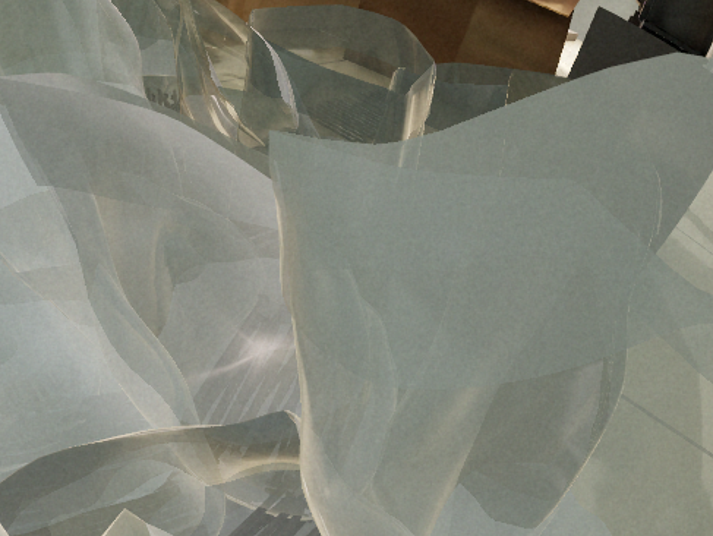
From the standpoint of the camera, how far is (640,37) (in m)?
0.239

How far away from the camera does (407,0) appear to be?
49.7 cm

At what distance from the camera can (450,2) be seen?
1.564ft

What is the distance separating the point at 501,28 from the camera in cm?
47.2

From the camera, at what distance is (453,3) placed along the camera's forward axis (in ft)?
1.563

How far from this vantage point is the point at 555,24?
0.441 meters

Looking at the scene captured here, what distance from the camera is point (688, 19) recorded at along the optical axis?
0.235 metres
